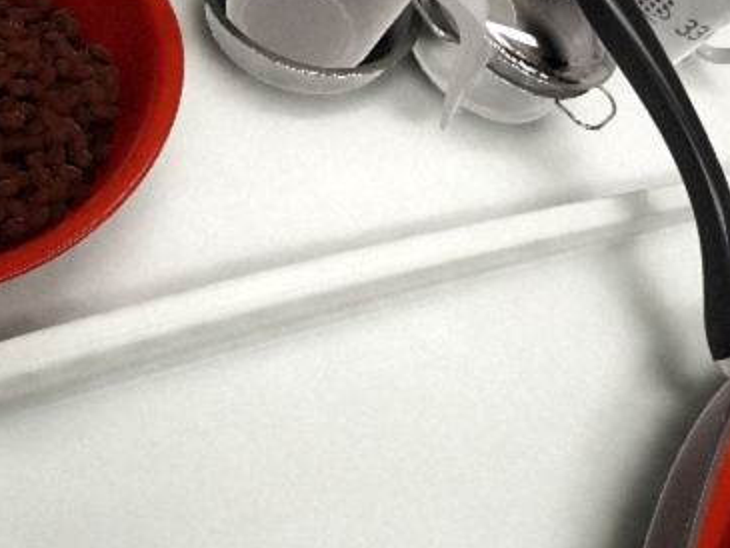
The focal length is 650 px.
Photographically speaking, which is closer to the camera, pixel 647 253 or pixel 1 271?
pixel 1 271

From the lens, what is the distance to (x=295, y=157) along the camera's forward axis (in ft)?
0.90

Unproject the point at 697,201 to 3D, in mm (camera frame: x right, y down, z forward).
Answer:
(142, -35, 257)

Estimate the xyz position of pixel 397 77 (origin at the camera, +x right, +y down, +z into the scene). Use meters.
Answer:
(0.018, -0.094, 0.307)

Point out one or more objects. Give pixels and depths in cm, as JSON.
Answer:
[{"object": "dark frying pan", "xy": [727, 313], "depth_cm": 26.2}]

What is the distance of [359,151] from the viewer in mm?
287

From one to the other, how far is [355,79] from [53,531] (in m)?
0.22

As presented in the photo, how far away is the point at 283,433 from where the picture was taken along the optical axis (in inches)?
9.26

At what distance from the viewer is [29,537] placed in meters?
0.19

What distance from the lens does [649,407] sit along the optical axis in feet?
0.99

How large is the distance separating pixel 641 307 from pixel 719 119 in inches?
7.08

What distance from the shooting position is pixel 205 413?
22.7cm

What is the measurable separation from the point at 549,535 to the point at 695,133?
18.0cm

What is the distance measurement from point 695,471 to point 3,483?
27.5 centimetres

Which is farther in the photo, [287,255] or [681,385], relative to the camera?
[681,385]

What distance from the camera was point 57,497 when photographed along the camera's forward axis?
0.20 meters

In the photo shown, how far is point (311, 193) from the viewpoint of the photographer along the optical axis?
10.75 inches

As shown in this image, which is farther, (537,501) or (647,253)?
(647,253)
